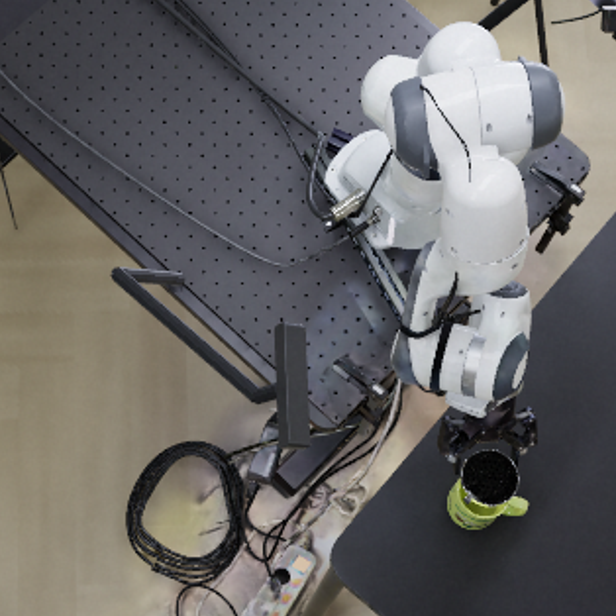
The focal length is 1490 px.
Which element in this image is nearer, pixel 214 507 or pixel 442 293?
pixel 442 293

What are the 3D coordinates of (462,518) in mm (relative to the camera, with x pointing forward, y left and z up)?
(2366, -246, -336)

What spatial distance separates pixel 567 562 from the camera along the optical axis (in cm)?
240.3

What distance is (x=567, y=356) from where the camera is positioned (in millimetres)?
2525

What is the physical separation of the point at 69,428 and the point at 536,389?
1110 millimetres

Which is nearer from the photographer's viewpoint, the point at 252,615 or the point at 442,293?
the point at 442,293

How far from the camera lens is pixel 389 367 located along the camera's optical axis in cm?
245.5

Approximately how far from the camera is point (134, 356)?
126.83 inches

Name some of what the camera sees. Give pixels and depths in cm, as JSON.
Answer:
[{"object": "black round drip tray", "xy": [495, 477], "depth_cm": 229.5}]

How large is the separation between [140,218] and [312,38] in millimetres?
459

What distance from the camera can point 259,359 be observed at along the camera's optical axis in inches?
96.62

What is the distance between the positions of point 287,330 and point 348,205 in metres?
0.513

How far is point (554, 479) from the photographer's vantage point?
2.448 m

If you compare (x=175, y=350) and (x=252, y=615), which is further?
(x=175, y=350)

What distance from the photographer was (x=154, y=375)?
10.533ft

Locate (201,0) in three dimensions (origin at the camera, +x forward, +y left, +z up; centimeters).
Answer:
(266.8, 18.9, 53.9)

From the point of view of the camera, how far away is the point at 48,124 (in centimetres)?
255.7

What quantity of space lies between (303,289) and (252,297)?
86 millimetres
